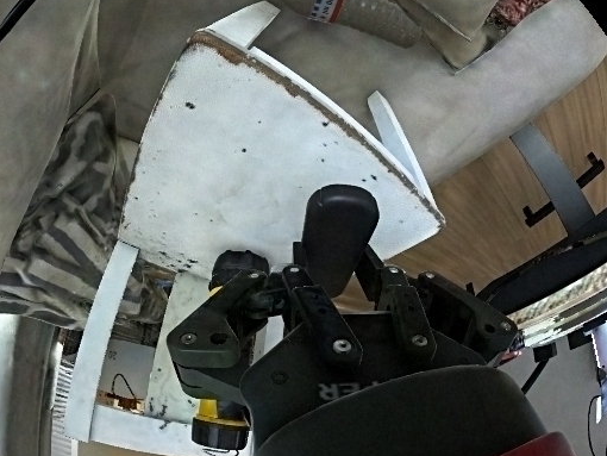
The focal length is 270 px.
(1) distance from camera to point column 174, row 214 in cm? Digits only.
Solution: 23.5
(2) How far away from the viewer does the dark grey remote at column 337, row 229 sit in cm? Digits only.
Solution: 14.0
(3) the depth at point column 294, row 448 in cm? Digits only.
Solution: 3.4
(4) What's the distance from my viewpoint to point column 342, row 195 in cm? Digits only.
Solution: 12.5
